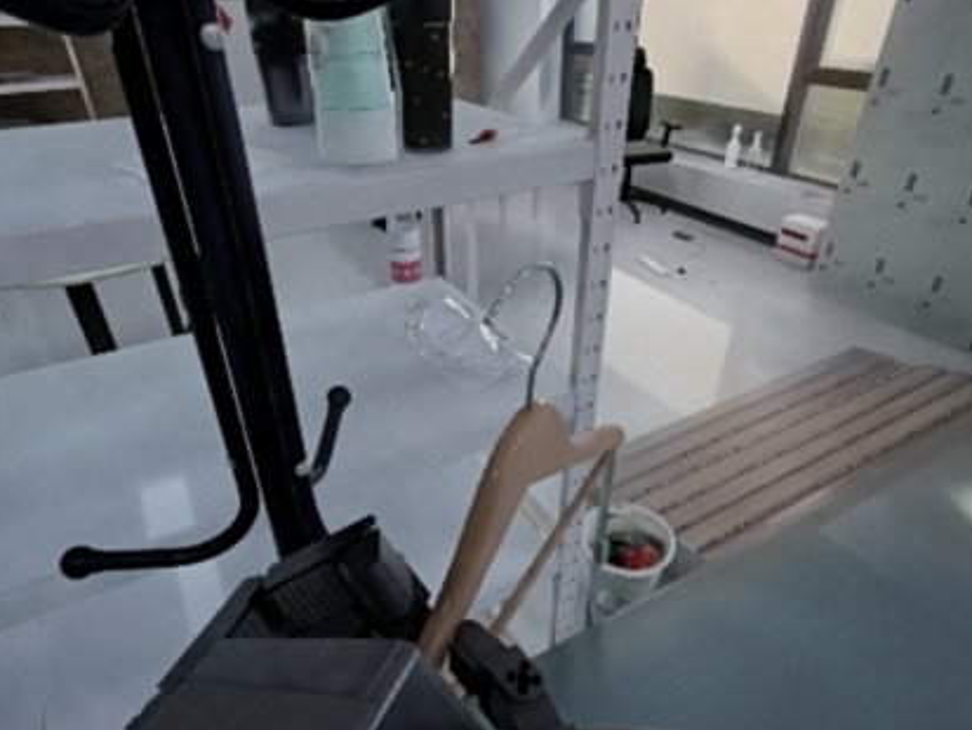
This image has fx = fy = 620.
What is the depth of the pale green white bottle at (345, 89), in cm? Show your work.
Real size ≈ 10.3 cm
Edge pixels: (315, 93), (400, 84)
Size in the image = √((400 - 315)² + (93 - 84)²) = 85 px
Depth = focal length × real size / size in the image = 620 × 10.3 / 85 = 75.1 cm
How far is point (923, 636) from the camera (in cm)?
154.9
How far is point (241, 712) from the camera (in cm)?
16.6
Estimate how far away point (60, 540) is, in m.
0.846
